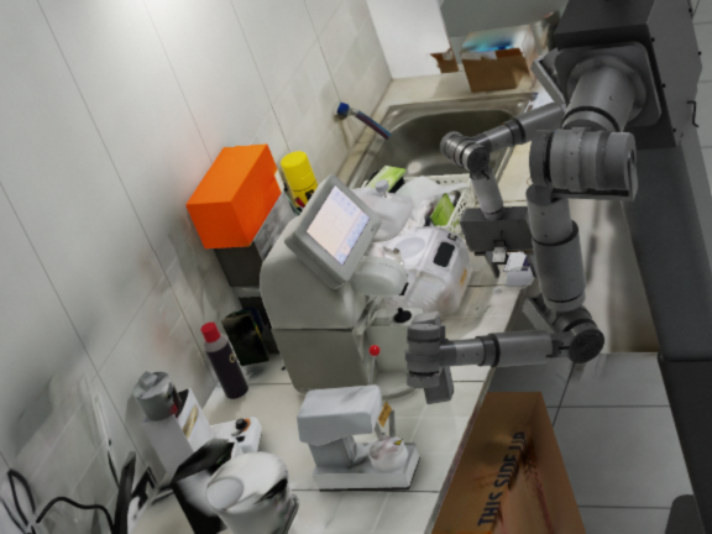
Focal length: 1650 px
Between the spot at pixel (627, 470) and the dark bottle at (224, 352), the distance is 1.31 m.
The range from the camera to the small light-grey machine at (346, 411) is 2.98 m.
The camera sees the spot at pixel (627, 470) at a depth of 4.21 m.
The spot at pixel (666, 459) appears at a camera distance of 4.20 m.
